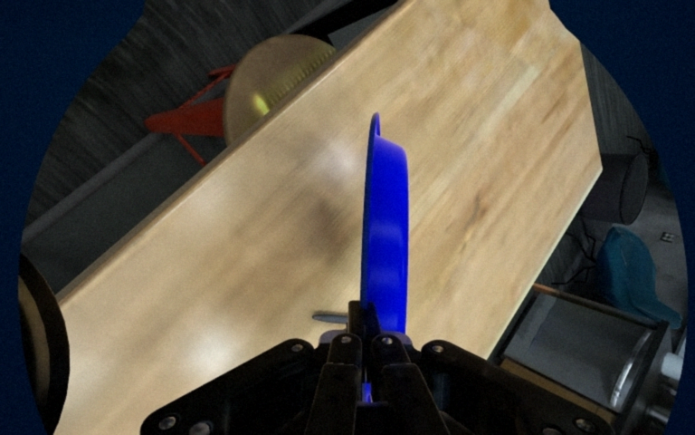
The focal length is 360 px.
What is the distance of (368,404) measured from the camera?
0.11m

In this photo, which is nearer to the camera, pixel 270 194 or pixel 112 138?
pixel 270 194

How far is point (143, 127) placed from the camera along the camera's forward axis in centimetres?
114.1

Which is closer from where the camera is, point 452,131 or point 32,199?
point 452,131

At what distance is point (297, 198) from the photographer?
1.245ft

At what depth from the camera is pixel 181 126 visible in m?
0.88

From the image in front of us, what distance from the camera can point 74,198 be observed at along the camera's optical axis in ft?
3.50

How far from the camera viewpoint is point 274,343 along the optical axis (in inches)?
15.45

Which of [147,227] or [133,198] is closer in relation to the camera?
[147,227]

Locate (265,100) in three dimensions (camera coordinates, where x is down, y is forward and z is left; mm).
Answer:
(-213, 646, 149)

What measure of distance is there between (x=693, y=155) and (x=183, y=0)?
143.5cm

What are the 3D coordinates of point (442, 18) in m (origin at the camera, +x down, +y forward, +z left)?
(-0.257, 0.460, -0.123)

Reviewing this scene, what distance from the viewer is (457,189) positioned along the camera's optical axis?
53.6 cm

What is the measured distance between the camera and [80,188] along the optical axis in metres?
1.07

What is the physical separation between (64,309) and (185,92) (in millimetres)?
1089

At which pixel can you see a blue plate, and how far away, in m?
(383, 289), 0.187 m

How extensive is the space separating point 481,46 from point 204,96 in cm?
100.4

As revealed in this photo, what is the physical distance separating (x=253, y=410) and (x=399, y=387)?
48 millimetres
